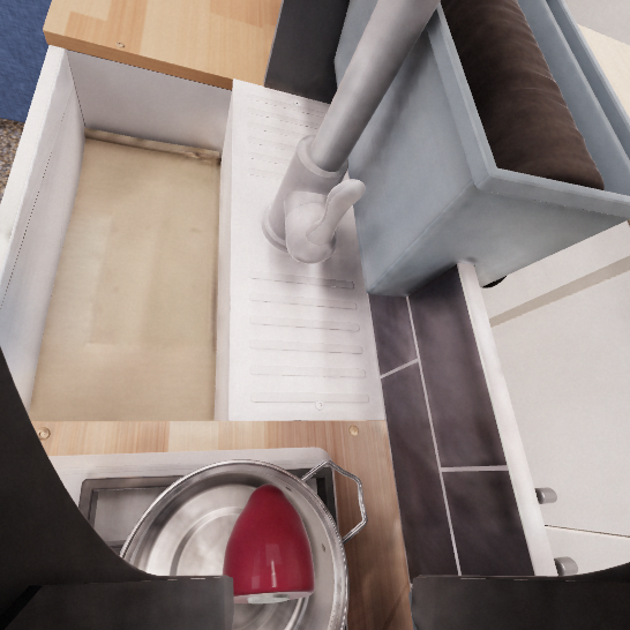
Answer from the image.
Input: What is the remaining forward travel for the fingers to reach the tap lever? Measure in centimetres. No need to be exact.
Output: 14cm
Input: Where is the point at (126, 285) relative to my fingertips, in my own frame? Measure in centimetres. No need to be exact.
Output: Left by 16cm, up by 8cm and forward by 25cm
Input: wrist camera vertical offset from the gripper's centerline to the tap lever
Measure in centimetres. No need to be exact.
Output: Up by 11cm
